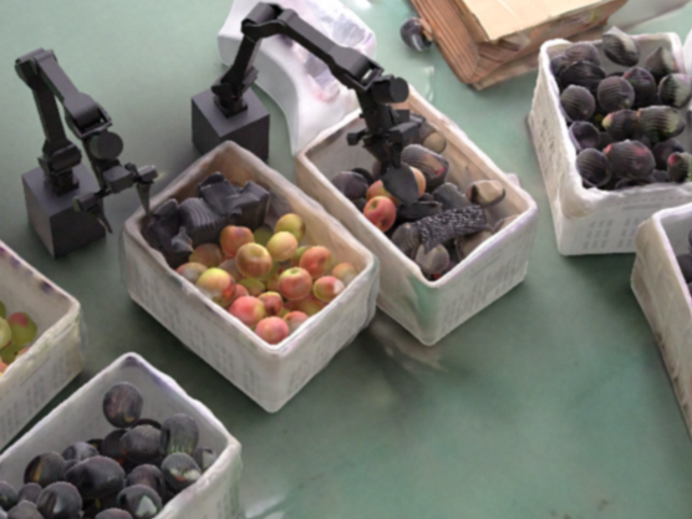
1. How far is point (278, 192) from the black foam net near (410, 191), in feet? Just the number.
1.0
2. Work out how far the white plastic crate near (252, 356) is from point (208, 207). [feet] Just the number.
1.3
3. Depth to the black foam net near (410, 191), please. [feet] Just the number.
14.5
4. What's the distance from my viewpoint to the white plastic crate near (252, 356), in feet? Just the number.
14.1
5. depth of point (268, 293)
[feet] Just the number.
14.5
